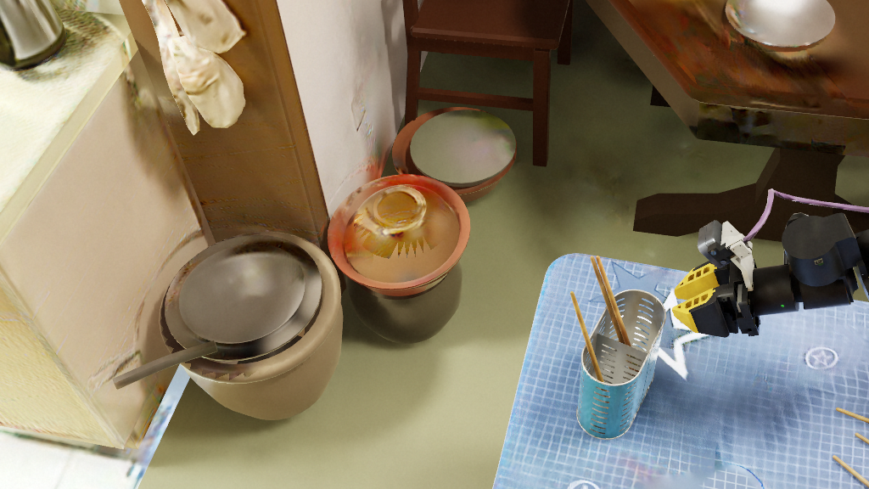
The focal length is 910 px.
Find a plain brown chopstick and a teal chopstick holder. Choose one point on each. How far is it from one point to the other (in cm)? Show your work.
Plain brown chopstick: at (598, 374), depth ≈ 118.9 cm
Teal chopstick holder: at (599, 422), depth ≈ 124.6 cm
Gap in the image plane ≈ 7.4 cm
Depth gap = 124.6 - 118.9 = 5.7 cm
Straight-line distance = √(gap in the image plane² + depth gap²) = √(7.4² + 5.7²) = 9.3 cm
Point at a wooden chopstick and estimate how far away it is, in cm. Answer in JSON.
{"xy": [610, 291], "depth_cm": 116.8}
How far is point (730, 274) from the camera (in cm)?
108.7
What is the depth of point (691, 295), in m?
1.148
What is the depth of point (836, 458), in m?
1.185
